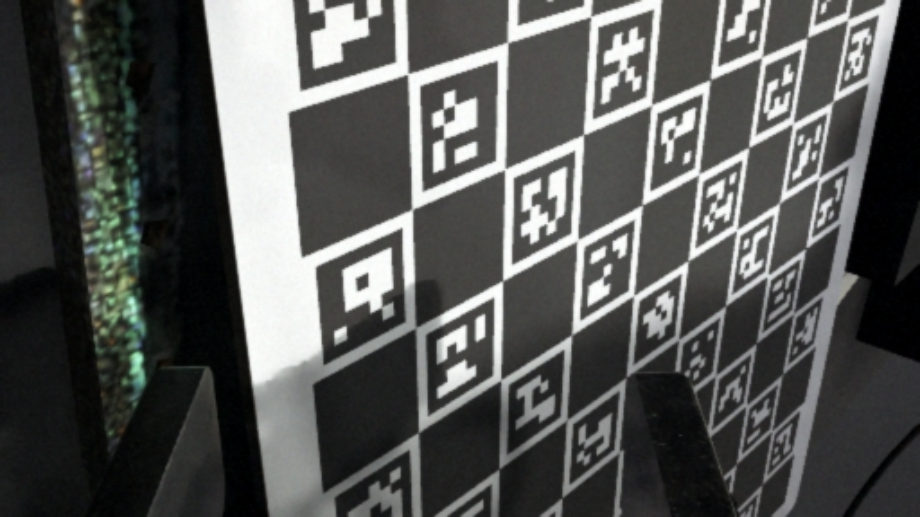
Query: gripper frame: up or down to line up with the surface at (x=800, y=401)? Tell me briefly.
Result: The gripper should go down.
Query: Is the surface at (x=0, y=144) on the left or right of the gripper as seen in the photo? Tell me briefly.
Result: Pretty sure it's left.
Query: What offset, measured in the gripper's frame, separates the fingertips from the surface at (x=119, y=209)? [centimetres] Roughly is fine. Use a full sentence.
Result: You'd move 5 centimetres to the left, 1 centimetre up and 4 centimetres forward.
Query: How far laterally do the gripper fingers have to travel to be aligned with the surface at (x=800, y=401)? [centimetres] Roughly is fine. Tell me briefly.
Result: Roughly 11 centimetres to the right for the surface at (x=800, y=401).
